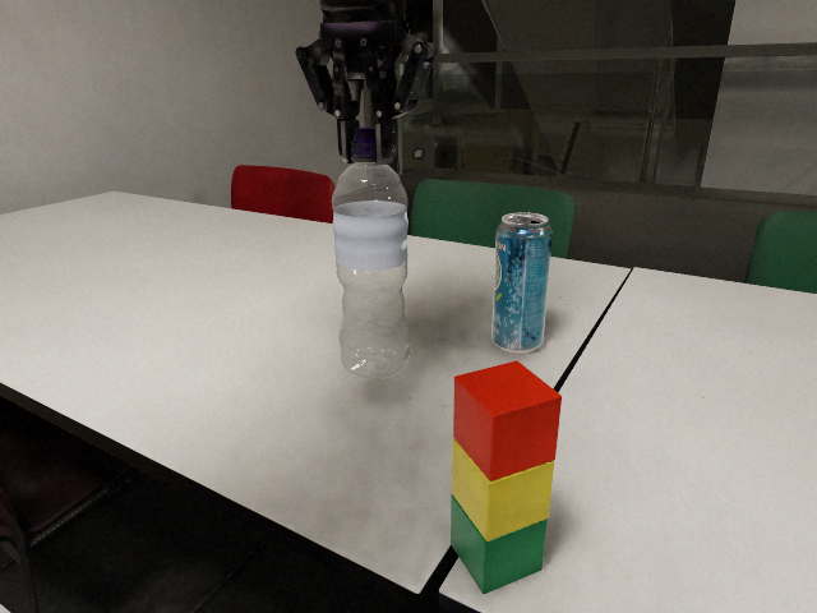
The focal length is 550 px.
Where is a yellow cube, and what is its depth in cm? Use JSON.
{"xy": [509, 499], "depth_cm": 35.4}
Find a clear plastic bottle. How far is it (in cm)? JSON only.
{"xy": [382, 215], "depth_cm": 50.2}
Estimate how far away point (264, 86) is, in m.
2.231
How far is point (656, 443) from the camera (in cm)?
52.7
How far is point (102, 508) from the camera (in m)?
1.473
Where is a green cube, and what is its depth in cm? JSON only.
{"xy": [476, 552], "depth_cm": 37.7}
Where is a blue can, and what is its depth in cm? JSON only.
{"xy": [525, 231], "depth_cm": 62.7}
